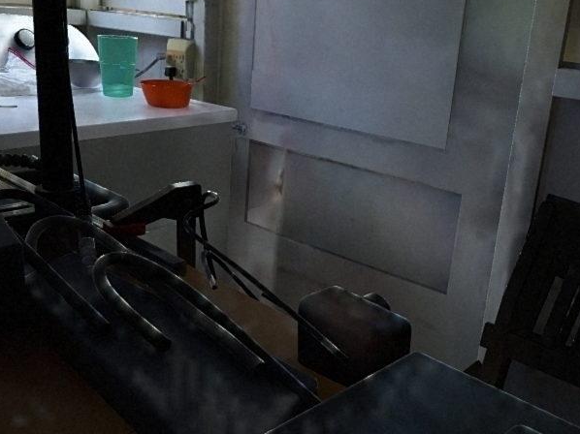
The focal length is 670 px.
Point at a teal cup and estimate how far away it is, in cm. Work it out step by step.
Position in the image: (123, 68)
Edge pixels: (117, 36), (117, 97)
Apparent span = 97 − 36 = 61 px
Real span ≈ 14.3 cm
Distance = focal length × real span / apparent span = 670 × 14.3 / 61 = 157.1 cm
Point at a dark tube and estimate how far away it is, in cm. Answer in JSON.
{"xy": [219, 334], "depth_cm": 45.0}
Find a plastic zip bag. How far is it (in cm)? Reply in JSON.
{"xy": [4, 81], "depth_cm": 148.5}
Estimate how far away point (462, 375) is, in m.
0.327
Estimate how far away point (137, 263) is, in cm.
53.0
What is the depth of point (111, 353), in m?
0.441
